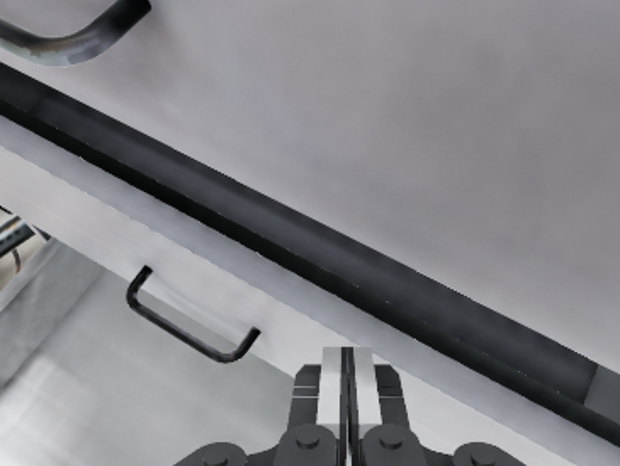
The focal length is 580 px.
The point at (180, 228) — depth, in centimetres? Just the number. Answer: 32.1
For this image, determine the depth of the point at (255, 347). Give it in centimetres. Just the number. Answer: 41.3
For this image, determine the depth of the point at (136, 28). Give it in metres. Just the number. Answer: 0.169
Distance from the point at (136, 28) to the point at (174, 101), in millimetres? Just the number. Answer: 27
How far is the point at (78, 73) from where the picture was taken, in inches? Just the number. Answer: 8.4
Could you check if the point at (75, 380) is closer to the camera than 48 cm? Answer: no
